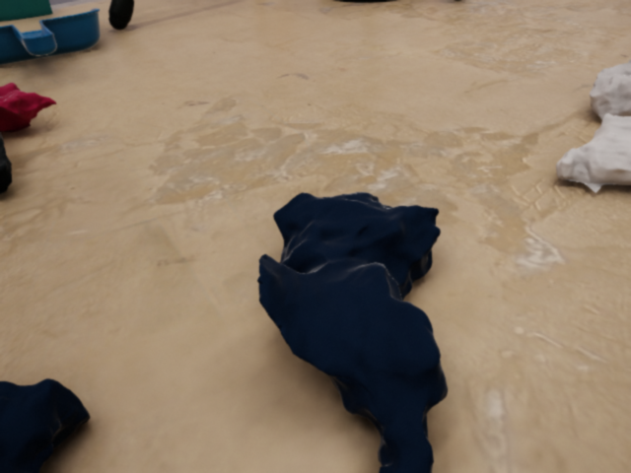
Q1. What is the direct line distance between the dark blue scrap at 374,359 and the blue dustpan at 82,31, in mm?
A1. 375 mm.

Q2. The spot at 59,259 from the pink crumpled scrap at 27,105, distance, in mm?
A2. 122 mm.

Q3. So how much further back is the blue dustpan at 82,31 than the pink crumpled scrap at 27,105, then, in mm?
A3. 125 mm.

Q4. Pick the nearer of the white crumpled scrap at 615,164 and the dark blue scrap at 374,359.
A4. The dark blue scrap.

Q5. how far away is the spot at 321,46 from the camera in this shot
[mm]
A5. 376 mm.

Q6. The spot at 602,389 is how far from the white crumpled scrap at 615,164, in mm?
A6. 102 mm.

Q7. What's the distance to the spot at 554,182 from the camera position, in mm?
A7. 202 mm.

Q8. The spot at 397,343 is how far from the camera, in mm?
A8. 107 mm.

